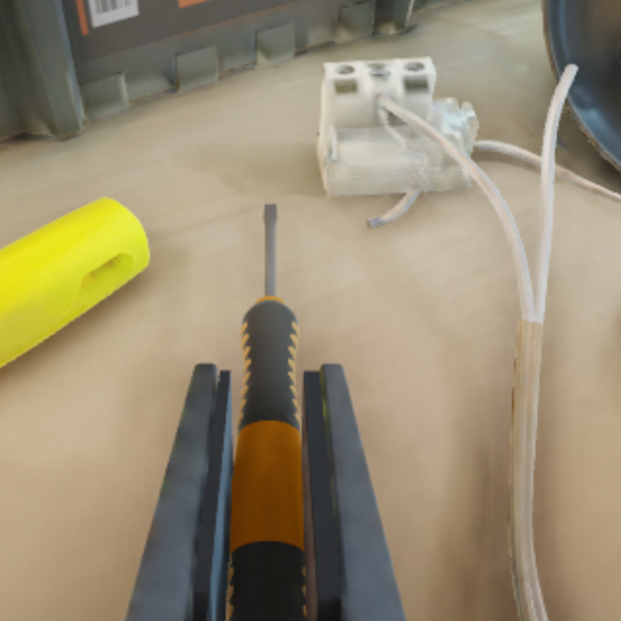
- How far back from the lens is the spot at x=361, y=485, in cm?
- It's 11.0 cm away.
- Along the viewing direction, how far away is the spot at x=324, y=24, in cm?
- 28.7 cm or so.
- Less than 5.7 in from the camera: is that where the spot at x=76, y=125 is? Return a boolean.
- false
